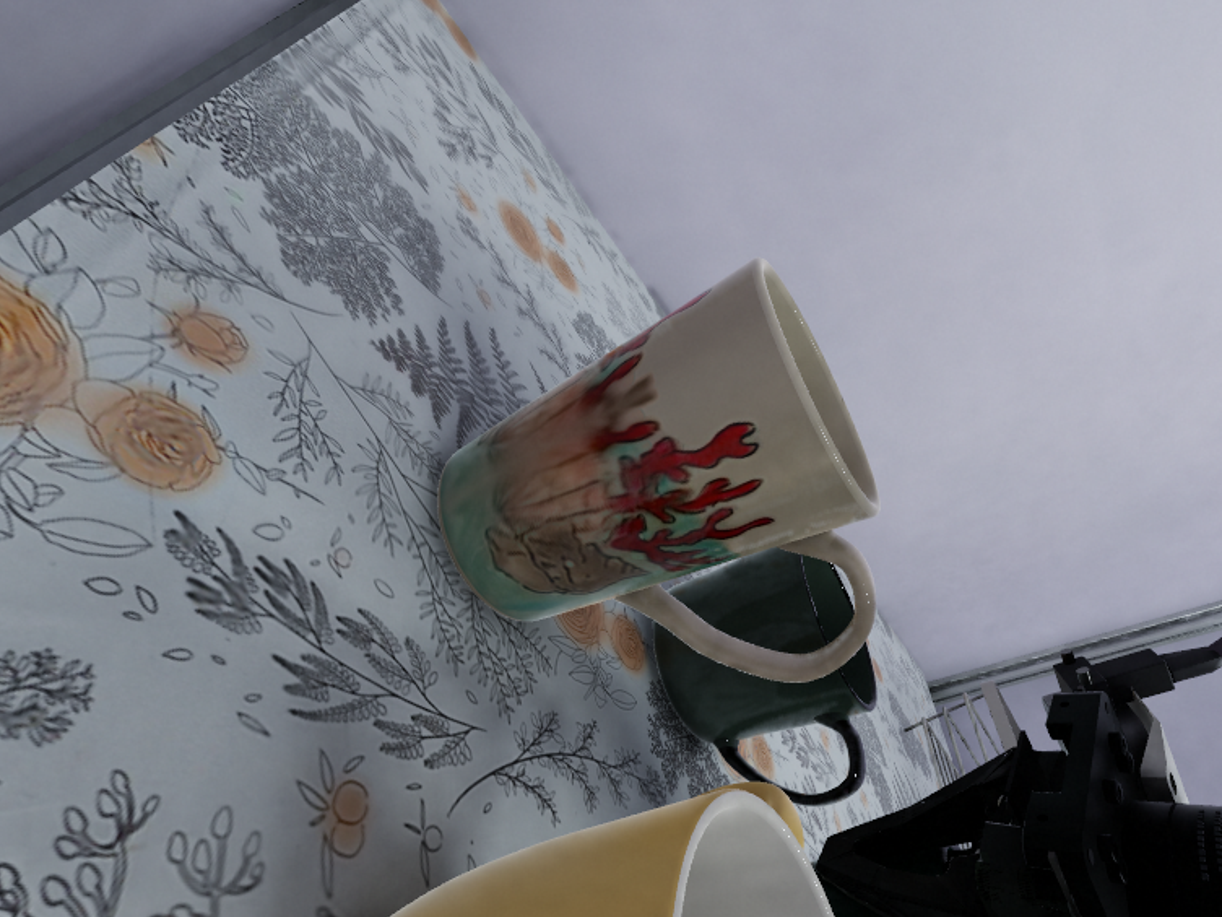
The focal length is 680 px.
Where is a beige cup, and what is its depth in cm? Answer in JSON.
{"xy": [688, 478], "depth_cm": 19.9}
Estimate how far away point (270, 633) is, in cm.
17.4
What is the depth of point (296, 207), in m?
0.25
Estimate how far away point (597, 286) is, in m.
0.49
